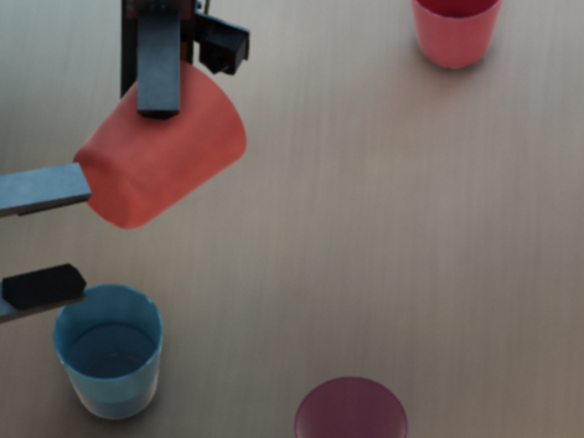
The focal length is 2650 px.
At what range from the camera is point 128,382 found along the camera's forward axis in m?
1.839

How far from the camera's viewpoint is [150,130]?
1508 mm

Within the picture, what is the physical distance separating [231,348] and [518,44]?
1.136 feet

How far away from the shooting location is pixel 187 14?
5.068ft

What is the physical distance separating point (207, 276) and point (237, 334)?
2.14 inches

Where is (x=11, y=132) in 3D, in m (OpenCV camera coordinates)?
(-0.215, -0.067, 2.036)

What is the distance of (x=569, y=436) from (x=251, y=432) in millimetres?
227

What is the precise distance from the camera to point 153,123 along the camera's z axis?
4.954 feet

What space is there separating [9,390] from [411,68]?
0.406 m

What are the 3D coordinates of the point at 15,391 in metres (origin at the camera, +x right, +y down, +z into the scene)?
(-0.200, 0.124, 1.919)

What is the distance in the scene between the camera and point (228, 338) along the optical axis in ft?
6.357

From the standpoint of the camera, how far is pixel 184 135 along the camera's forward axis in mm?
1513

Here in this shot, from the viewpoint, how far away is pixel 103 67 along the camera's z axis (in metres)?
2.066

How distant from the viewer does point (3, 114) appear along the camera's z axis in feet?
6.709
